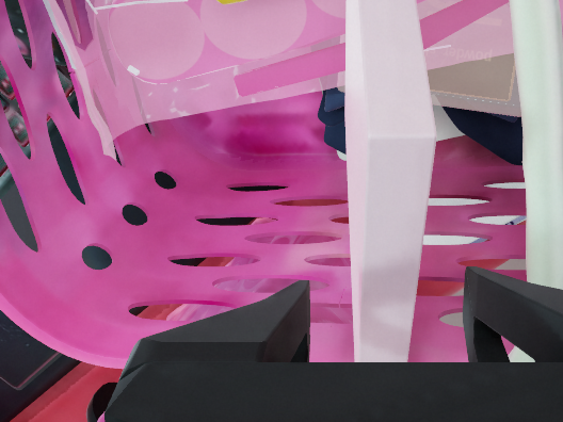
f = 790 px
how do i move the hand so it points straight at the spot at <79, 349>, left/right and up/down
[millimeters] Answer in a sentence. That's 98 millimeters left and 53 millimeters down.
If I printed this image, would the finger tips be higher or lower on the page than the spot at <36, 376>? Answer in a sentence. The finger tips are higher in the image.
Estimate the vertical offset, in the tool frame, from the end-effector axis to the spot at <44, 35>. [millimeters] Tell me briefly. 41 millimeters up in the tool frame.
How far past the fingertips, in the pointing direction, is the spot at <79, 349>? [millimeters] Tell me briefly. Roughly 61 millimeters ahead of the tips.
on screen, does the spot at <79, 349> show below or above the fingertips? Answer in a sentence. The spot at <79, 349> appears below the fingertips in the photo.
